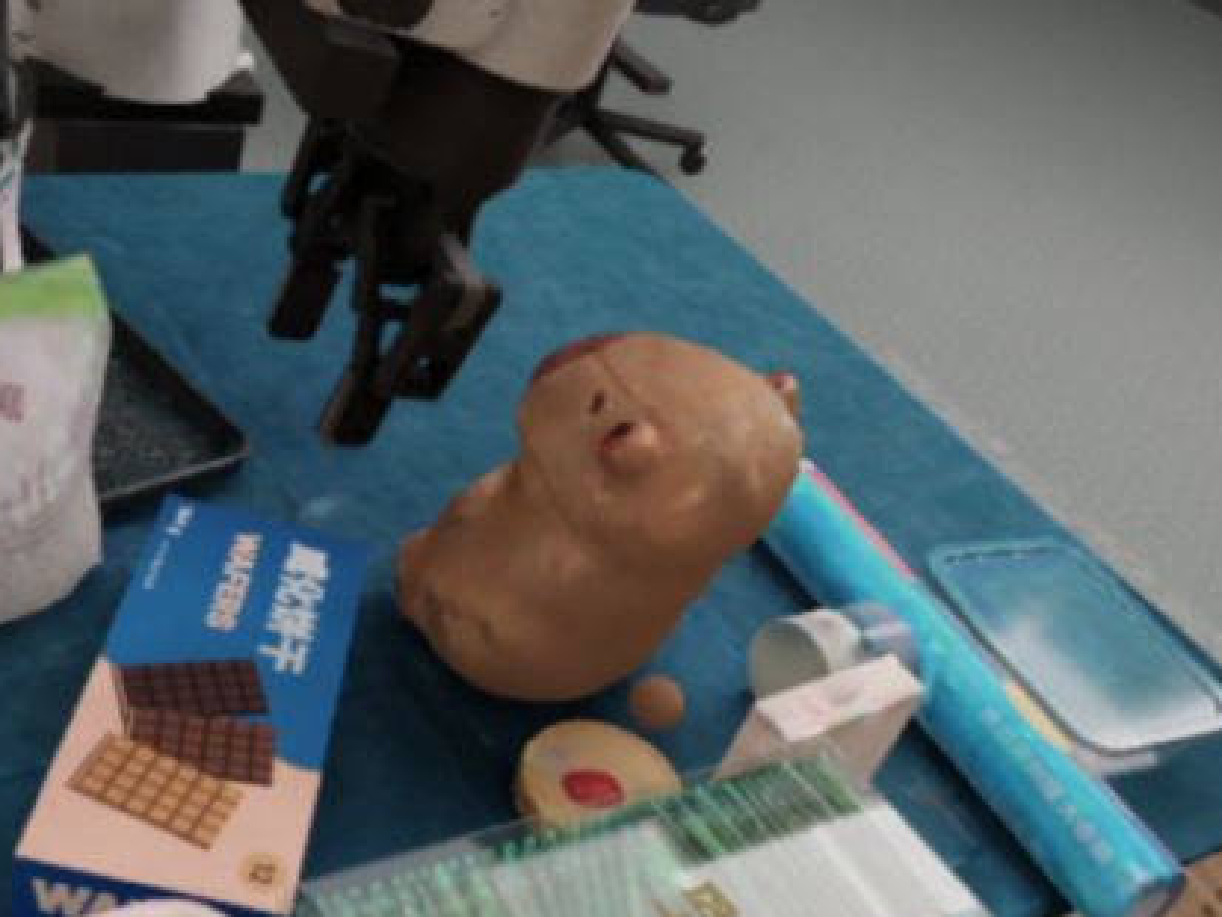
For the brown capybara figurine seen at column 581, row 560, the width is 4.1 inches.
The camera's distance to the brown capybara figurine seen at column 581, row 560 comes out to 23.0 inches.
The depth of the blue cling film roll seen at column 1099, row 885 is 24.4 inches.
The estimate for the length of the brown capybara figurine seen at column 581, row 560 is 7.1 inches.
